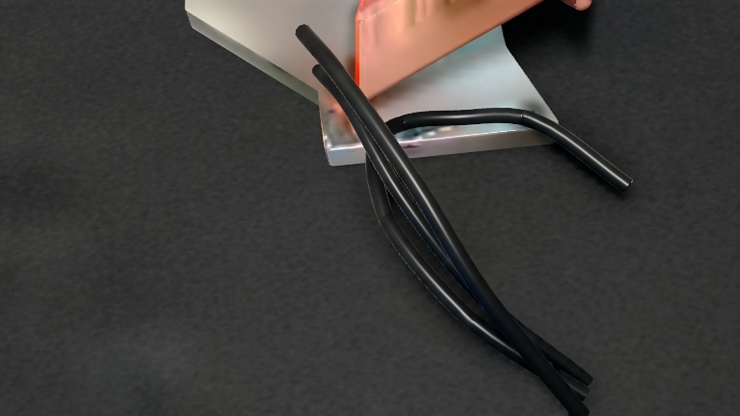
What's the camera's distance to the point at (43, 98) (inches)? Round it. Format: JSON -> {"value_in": 14}
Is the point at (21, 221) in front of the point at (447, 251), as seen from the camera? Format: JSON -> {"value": false}
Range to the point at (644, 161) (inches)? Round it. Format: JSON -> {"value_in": 13}
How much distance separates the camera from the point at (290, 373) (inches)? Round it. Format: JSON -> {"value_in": 12}
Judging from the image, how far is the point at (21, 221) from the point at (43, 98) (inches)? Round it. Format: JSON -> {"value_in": 2}
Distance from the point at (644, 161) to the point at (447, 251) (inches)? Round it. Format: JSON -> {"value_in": 3}
